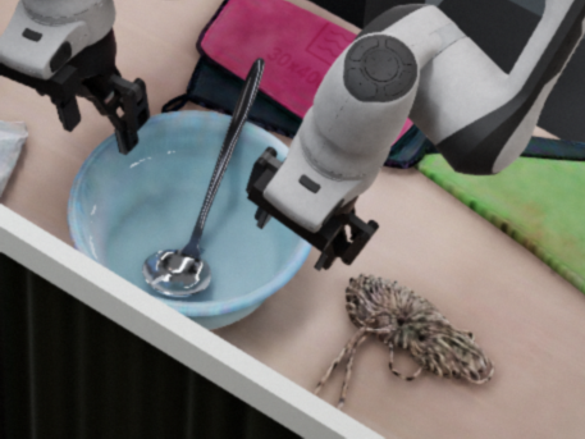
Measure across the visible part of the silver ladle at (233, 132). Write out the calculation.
Actual size ~ 15.2 cm
Opposite edges: (212, 193), (261, 57)
Size in the image = sqrt((261 - 212)**2 + (193 - 57)**2) = 145 px
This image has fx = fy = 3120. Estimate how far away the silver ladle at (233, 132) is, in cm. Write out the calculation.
Distance = focal length * actual size / size in the image = 3120 * 15.2 / 145 = 327.1 cm
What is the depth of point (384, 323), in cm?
324.0
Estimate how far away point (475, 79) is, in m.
2.946
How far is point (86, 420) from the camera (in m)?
2.105
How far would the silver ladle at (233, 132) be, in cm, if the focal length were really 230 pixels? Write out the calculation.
Distance = focal length * actual size / size in the image = 230 * 15.2 / 145 = 24.1 cm
